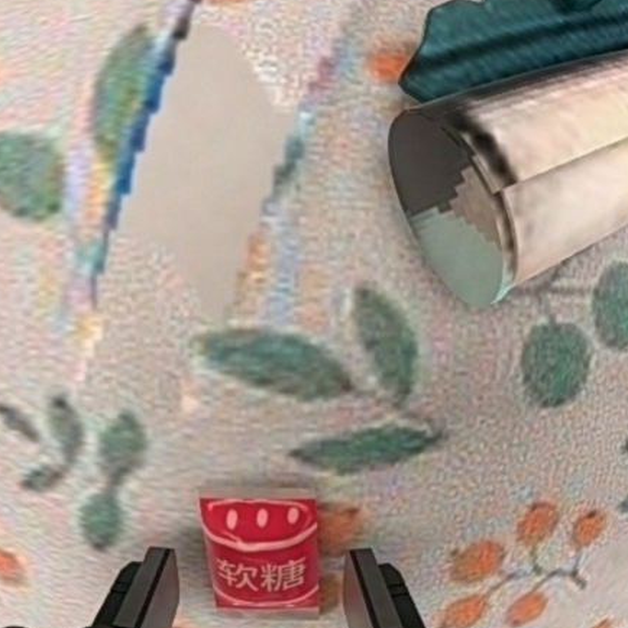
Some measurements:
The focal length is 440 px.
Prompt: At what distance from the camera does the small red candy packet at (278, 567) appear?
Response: 11.5 cm

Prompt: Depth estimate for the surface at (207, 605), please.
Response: 12.5 cm

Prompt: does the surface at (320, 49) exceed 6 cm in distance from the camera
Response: yes

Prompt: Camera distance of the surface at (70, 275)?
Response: 11.3 cm

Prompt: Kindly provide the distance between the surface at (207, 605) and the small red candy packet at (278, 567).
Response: 3.8 cm

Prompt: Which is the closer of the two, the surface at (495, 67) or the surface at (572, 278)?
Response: the surface at (495, 67)

